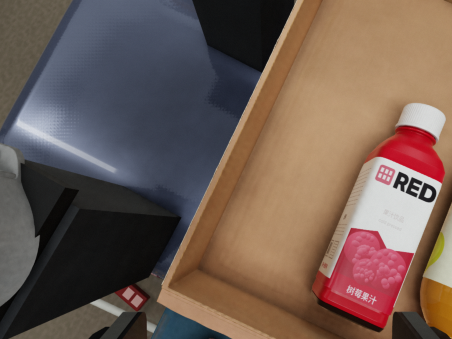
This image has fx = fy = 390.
Any idea how wide the red juice bottle at pixel (374,229) is (inches)? Answer in a sentence. A gripper closing on the red juice bottle at pixel (374,229) needs an opening of about 2.7 inches.
Whats the length of the red juice bottle at pixel (374,229)
Measure in inches. Answer in a sentence. A ruler laid along the red juice bottle at pixel (374,229) would read about 6.6 inches.
